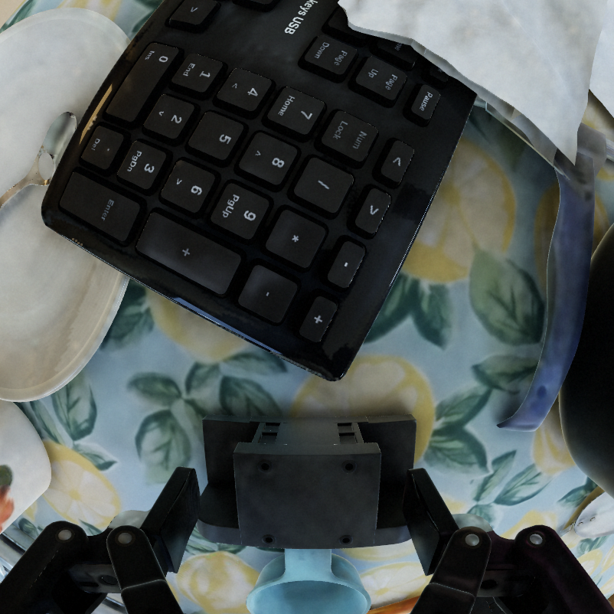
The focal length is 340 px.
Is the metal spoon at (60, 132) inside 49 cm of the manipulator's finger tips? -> yes
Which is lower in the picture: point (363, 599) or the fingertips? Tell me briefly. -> In the picture, point (363, 599) appears lower than the fingertips.
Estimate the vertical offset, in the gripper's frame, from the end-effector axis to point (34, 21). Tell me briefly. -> It's 22.7 cm up.
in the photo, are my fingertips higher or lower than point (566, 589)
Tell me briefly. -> In the photo, the fingertips appear higher than point (566, 589).
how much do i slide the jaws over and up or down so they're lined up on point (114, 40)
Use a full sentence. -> Move the gripper 8.5 cm to the left and 18.8 cm up.
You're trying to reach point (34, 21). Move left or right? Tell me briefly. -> Left.
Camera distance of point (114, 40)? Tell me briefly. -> Roughly 11.0 cm.
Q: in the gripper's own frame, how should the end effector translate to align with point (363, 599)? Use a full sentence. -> Move the gripper 3.6 cm to the right and 10.8 cm down.
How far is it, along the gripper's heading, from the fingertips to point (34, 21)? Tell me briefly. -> Point (34, 21): 0.7 cm.
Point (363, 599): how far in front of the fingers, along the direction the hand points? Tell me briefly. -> About 0.6 cm.
